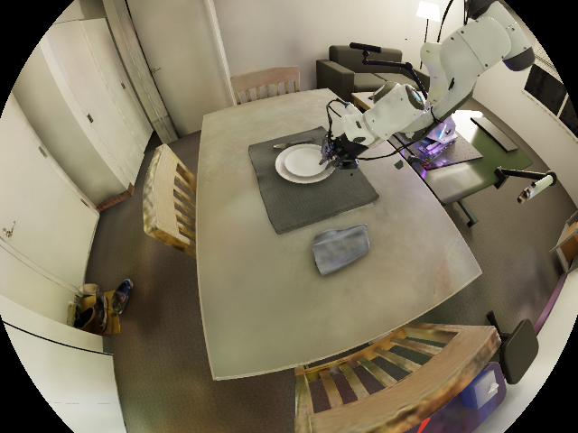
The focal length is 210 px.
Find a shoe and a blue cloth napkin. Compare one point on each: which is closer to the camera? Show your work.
Shoe: at (99, 314), depth ≈ 104.9 cm
Blue cloth napkin: at (336, 256), depth ≈ 45.8 cm
Compare the depths: 45.8 < 104.9
Answer: blue cloth napkin
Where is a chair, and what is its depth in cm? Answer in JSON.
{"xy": [155, 212], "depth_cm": 47.7}
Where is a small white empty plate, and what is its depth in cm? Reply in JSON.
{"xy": [307, 156], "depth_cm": 69.3}
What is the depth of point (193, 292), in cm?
122.6
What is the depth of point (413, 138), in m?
0.461
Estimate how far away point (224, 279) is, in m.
0.489
